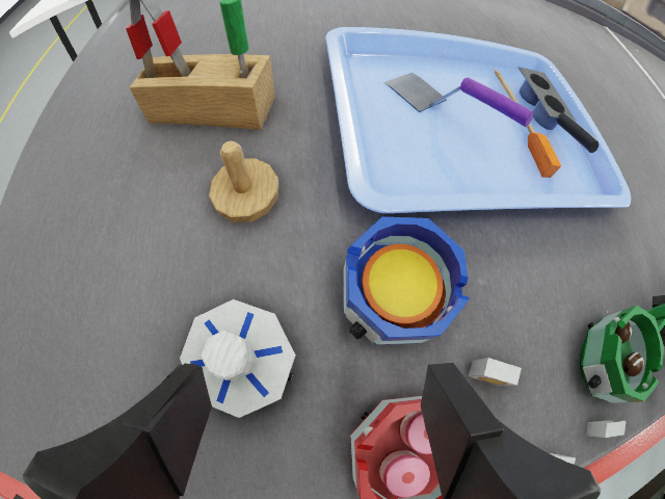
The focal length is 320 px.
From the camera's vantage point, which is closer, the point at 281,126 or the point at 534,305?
the point at 534,305

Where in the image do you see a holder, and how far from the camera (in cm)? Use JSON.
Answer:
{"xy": [215, 94], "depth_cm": 25.6}

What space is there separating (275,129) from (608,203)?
354 mm

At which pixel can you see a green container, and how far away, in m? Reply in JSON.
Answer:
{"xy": [610, 349], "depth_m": 0.177}

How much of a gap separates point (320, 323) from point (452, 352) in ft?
0.34

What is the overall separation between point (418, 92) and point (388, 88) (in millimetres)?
34

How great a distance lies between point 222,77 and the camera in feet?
0.82

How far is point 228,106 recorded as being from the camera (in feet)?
0.89

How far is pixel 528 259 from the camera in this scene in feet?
0.84

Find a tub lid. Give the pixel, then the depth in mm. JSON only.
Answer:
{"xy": [246, 384], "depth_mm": 196}

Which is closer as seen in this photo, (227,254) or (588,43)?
(227,254)

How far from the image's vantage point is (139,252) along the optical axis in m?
0.24

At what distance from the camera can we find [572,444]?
19.1 cm

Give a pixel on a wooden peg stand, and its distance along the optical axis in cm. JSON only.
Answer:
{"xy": [239, 202], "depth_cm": 25.2}

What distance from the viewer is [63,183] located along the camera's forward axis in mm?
270

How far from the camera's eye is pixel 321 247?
252 millimetres

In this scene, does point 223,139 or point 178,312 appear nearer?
point 178,312

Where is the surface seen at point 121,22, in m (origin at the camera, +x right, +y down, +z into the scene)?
(-0.402, -0.432, 0.413)

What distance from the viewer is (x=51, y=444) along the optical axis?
0.17 m

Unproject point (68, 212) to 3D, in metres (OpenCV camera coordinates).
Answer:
(-0.276, -0.038, 0.256)

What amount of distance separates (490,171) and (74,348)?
42.2cm
